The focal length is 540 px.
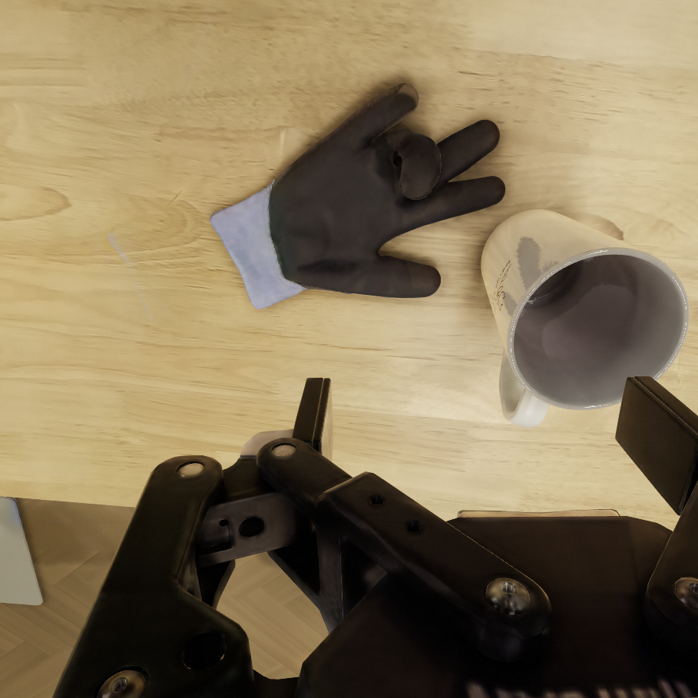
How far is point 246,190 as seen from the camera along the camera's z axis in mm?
358

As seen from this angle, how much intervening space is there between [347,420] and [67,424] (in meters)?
0.230

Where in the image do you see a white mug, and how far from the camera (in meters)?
(568,315), 0.345 meters

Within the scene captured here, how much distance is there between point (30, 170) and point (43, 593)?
1590mm

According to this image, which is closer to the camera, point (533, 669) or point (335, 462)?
point (533, 669)

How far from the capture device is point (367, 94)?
12.97 inches

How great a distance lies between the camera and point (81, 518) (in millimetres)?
1416

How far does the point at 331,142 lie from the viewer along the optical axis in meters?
0.330

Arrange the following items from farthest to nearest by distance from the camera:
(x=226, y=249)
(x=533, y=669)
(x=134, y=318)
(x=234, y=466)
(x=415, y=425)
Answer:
(x=415, y=425) > (x=134, y=318) > (x=226, y=249) > (x=234, y=466) > (x=533, y=669)

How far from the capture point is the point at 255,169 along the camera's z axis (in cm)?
35.2

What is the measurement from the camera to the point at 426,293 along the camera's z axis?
1.201 ft

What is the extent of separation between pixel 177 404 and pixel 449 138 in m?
0.283

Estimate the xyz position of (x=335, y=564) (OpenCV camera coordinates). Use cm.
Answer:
(-0.2, 3.9, 9.6)

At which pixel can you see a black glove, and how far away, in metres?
(352, 187), 0.341 metres

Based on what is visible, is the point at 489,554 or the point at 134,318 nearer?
the point at 489,554

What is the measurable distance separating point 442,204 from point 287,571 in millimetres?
273

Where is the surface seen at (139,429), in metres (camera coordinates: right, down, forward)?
(-0.172, 0.066, 0.446)

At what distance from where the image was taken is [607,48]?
1.024 feet

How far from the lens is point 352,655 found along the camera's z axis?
7.1 centimetres
